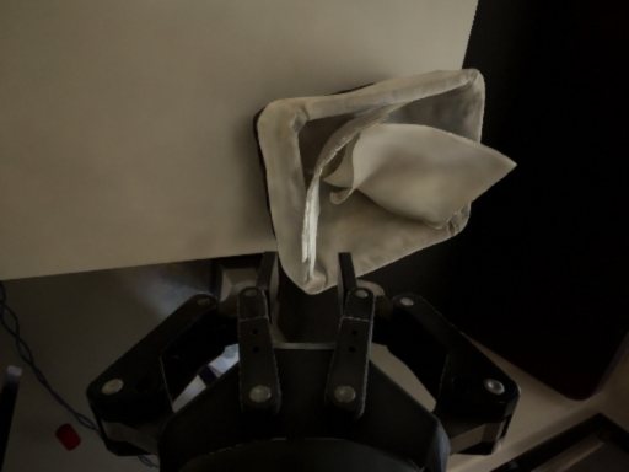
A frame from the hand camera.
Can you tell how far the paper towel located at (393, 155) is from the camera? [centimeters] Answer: I'd estimate 29.7 cm.
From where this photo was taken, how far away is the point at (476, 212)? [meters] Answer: About 0.899 m from the camera.
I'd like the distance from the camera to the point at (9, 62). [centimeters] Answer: Depth: 22.1 cm.
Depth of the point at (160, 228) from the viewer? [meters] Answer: It's roughly 0.301 m from the lens.
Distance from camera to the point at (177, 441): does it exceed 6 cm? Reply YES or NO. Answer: YES.
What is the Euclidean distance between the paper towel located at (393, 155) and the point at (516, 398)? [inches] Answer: Around 8.5 in, point to point.
